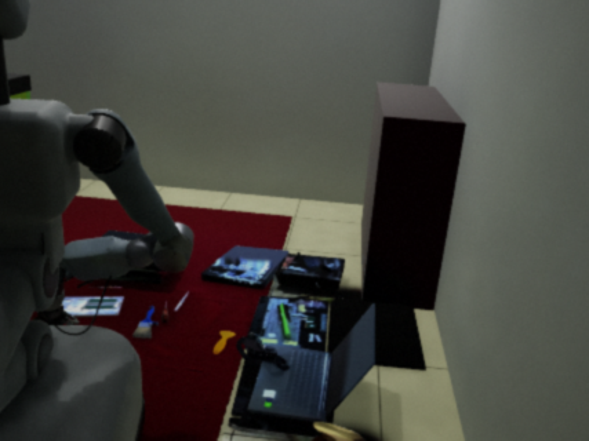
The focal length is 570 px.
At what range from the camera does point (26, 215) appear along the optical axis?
1.172 meters

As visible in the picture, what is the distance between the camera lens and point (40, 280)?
121.1 cm

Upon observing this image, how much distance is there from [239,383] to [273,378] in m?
0.104

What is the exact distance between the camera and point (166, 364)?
170.8cm

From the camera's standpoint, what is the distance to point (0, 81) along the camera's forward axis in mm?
1154

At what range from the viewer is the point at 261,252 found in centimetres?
239.4

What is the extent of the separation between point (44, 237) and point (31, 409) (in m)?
0.353

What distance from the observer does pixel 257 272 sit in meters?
2.228

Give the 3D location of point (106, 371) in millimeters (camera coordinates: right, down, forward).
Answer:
(-406, 327, 1235)

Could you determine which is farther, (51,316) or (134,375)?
(51,316)

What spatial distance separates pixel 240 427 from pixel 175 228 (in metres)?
0.547

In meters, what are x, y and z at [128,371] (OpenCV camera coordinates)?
(-0.367, 0.335, 1.267)

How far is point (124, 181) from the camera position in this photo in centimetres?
125.5

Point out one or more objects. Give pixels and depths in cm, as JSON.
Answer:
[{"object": "black strap", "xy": [283, 363], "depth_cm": 168.3}, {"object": "blue handled brush", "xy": [146, 324], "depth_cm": 187.9}, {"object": "green black cylinder", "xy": [283, 310], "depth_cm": 197.6}, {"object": "open grey laptop", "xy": [313, 378], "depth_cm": 163.2}]

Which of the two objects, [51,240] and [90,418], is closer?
[90,418]

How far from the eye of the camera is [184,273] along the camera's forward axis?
2252mm

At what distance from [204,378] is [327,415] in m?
0.401

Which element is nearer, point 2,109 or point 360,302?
point 2,109
